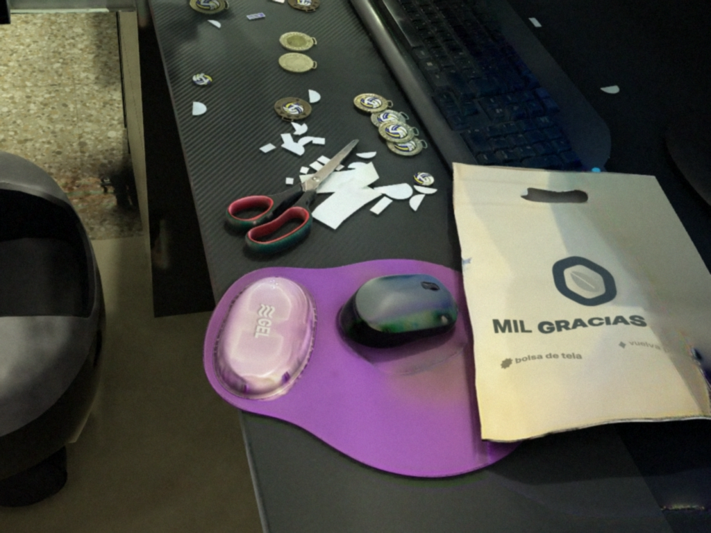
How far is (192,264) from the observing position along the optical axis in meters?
1.65

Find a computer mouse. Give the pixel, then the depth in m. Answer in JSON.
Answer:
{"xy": [380, 316], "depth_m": 0.657}

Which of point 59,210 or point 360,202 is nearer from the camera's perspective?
point 360,202

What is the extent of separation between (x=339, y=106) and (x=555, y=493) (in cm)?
45.7

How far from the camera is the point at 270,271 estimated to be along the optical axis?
0.72 m

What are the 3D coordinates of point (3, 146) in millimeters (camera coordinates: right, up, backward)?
(-805, 275, -2032)

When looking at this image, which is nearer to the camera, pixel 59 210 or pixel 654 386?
pixel 654 386

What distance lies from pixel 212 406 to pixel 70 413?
0.33 meters

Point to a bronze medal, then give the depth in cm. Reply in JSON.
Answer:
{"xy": [297, 110], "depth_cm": 88.0}

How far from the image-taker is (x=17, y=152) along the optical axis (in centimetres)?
202.2

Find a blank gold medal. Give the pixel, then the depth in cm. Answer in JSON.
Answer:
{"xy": [296, 42], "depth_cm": 97.0}

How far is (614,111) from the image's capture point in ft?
3.12

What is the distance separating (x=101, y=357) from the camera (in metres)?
1.40

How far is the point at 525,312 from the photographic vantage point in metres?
0.69

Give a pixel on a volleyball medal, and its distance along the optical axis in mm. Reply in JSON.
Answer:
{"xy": [400, 149], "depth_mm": 854}

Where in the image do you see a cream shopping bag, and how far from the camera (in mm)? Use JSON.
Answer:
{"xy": [610, 252], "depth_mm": 745}

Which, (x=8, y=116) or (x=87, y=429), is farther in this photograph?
(x=8, y=116)

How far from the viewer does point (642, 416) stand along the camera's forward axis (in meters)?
0.61

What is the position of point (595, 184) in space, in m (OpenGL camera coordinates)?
(0.218, 0.075, -0.807)

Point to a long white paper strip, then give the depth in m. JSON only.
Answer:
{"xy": [337, 202], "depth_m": 0.786}

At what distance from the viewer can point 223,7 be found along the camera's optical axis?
3.295 feet

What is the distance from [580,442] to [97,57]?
2.00 m

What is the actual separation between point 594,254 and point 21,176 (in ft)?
3.44
